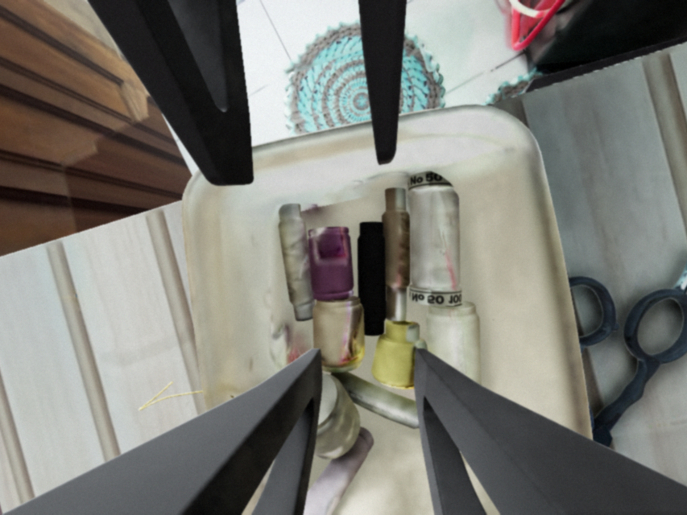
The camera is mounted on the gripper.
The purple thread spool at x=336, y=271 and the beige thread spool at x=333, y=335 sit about 2.4 cm from each other.
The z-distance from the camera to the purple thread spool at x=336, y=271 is 11.5 cm.
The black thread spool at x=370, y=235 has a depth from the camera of 11.7 cm.
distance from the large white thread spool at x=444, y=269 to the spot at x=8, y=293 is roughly 22.1 cm
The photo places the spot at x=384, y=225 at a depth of 12.0 cm.
